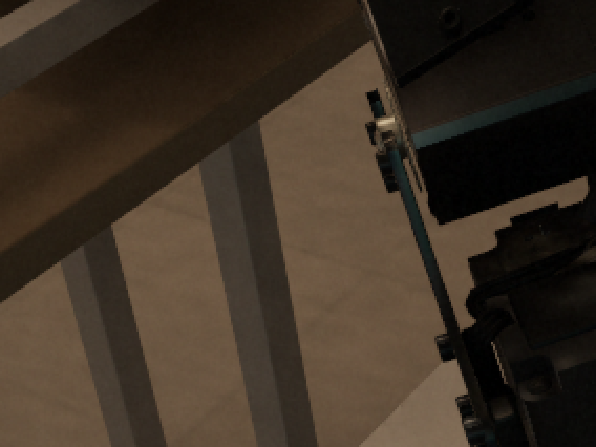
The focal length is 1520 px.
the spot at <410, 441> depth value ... 575 mm
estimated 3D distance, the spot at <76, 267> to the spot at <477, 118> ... 874 mm
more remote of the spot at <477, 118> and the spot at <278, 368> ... the spot at <278, 368>
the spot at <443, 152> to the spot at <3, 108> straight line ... 462 mm
